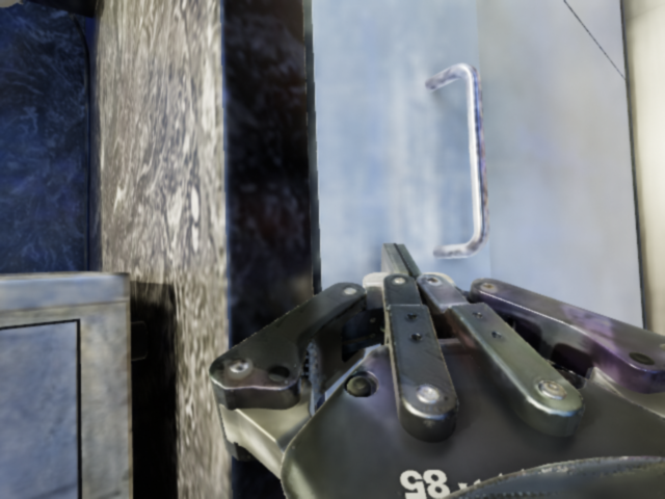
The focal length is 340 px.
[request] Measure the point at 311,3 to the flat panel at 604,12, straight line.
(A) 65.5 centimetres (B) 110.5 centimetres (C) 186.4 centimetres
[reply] A
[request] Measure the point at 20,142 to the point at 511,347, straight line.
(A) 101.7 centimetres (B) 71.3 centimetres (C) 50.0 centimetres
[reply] B
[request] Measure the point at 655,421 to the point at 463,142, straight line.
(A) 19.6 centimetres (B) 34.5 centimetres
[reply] A
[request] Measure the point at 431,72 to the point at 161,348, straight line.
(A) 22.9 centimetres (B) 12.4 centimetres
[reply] A
